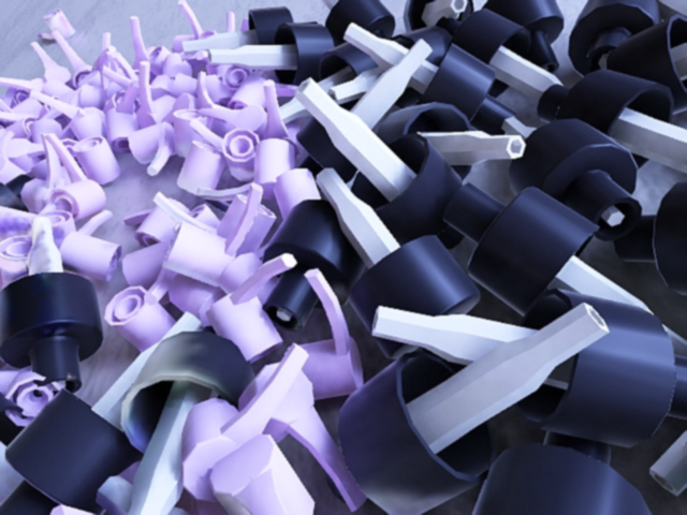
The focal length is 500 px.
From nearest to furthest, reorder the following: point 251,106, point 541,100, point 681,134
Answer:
point 681,134, point 541,100, point 251,106

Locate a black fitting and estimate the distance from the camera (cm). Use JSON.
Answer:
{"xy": [542, 235], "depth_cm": 12.3}

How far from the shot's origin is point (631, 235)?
0.458 ft

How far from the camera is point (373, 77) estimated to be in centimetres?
19.5

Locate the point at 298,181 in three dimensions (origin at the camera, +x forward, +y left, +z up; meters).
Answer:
(0.182, 0.016, 0.028)

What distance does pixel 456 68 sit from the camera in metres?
0.18

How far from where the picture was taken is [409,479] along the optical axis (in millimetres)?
99

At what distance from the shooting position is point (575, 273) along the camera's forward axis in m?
0.13

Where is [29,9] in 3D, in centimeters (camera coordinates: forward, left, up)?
(50.5, 31.8, 25.2)

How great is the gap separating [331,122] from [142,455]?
104 mm

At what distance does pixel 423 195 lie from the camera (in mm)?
143

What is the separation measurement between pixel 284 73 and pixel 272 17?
0.095ft

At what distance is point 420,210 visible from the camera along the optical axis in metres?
0.14

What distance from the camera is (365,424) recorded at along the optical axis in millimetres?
105

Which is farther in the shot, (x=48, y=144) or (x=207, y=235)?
(x=48, y=144)

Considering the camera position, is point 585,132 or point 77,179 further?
point 77,179

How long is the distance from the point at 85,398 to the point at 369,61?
16.6 cm

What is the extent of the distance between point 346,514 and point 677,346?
3.53 inches
